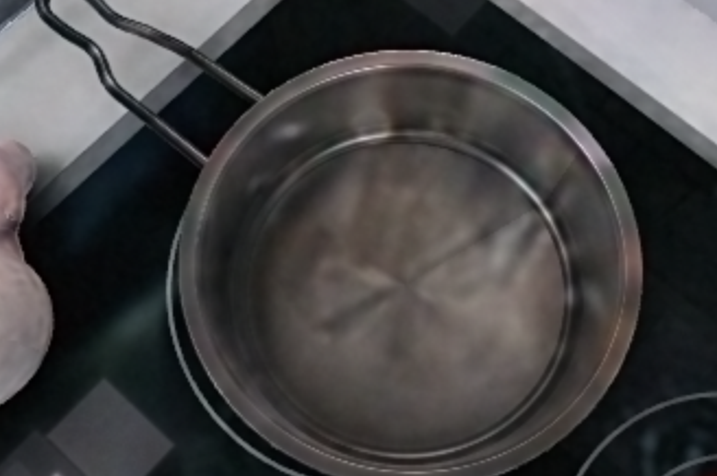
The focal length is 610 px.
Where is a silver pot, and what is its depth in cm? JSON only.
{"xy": [398, 348], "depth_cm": 15.1}
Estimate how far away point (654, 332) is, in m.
0.155
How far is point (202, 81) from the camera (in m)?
0.170
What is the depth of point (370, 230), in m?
0.159
